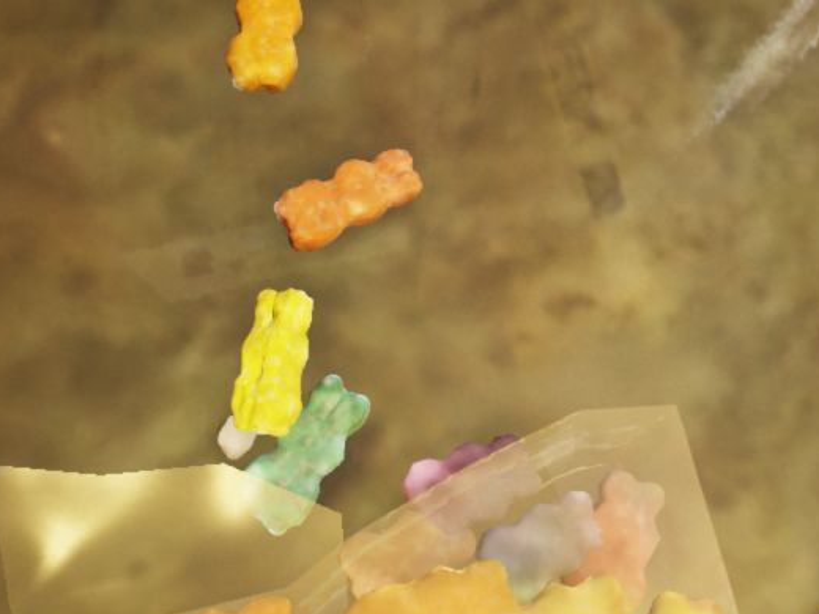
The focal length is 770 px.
Distance of the yellow-orange gummy bear located at (x=270, y=55) relative to the yellow gummy bear located at (x=282, y=350)? 0.063 metres.
the orange gummy bear located at (x=372, y=186) how wide 0.012 metres.
What would the yellow gummy bear located at (x=282, y=350) measure tip to tip? 0.027 metres.
What's the real length of the orange gummy bear located at (x=372, y=186), longest dimension? 0.029 metres.
